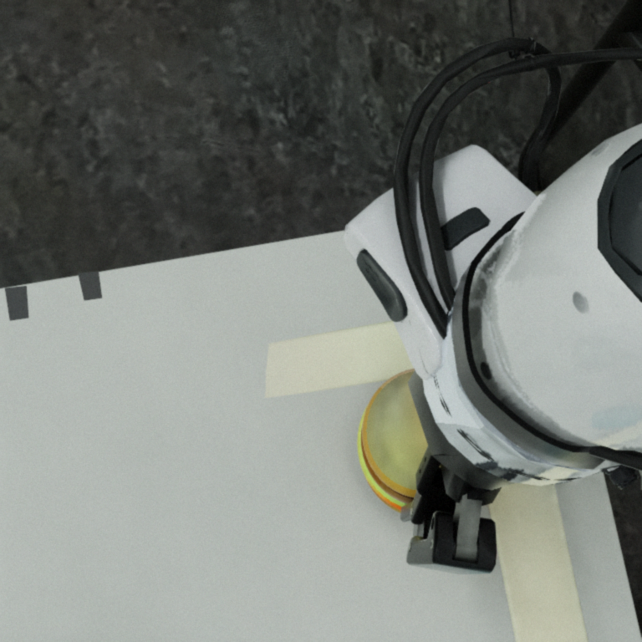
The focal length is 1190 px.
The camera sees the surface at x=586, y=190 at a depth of 31 centimetres.
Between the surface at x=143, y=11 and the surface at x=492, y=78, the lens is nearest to the surface at x=492, y=78.
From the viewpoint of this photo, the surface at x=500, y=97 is 157 centimetres away.
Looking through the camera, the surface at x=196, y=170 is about 157 centimetres away.
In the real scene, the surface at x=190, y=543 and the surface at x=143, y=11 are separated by 115 centimetres, point to point.
